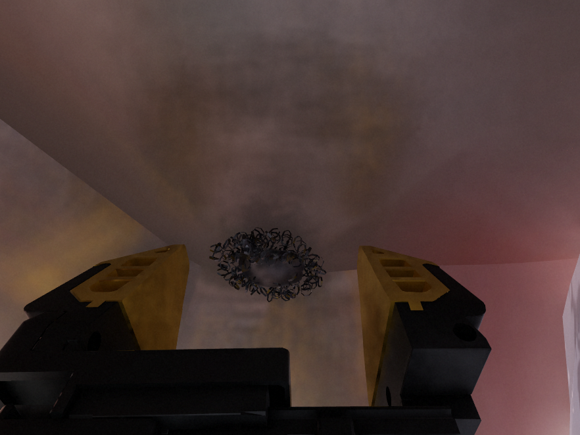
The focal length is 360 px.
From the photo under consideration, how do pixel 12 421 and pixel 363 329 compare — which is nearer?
pixel 12 421

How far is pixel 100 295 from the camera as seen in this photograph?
109 millimetres

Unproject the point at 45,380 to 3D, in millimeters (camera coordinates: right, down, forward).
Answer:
(-58, 39, 86)

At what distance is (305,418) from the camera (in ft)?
0.26

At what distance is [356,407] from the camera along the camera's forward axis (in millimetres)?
79

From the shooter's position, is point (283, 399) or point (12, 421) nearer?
point (12, 421)

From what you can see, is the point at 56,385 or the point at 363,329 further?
the point at 363,329

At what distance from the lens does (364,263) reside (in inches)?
5.82

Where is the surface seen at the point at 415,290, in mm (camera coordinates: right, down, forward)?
(43, 25, 120)

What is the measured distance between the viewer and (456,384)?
0.10 meters

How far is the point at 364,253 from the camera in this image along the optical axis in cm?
14.8

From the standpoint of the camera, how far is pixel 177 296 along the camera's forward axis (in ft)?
0.50

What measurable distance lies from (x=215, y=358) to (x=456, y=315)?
2.56 inches

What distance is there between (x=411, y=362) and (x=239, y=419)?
0.05 metres

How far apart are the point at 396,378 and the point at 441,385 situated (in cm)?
1.2

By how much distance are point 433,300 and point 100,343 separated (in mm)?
93

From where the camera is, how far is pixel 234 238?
16.9 cm
